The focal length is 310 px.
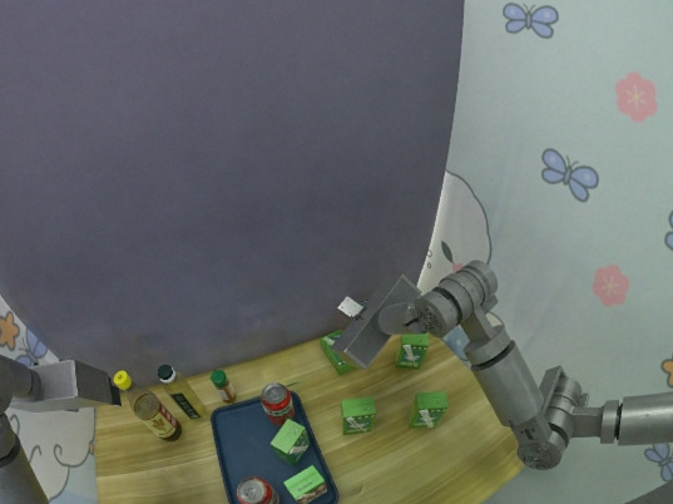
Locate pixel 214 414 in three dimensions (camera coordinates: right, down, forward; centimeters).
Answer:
(-27.8, 37.3, 60.2)

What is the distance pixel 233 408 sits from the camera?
623mm

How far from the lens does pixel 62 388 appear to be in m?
0.22

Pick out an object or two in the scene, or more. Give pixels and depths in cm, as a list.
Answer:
- vinegar bottle (162, 419): 49.0 cm
- green drink box (361, 409): 54.3 cm
- yellow oil bottle (178, 391): 50.9 cm
- red can (276, 406): 54.1 cm

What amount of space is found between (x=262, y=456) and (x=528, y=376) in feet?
1.75

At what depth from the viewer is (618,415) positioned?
0.23 meters

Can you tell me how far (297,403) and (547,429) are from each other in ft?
1.72

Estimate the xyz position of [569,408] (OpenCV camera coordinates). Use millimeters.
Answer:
(316, 208, 294)

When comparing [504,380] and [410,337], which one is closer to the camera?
[504,380]

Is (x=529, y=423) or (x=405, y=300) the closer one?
(x=529, y=423)

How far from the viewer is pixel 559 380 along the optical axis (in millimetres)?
353

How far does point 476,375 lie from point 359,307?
243 mm

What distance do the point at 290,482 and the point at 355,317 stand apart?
12.29 inches

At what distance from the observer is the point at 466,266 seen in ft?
1.12

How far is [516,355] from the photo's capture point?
0.29 meters

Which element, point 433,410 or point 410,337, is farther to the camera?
point 410,337

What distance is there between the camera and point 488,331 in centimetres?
30.6

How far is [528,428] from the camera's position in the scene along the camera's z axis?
0.28 metres
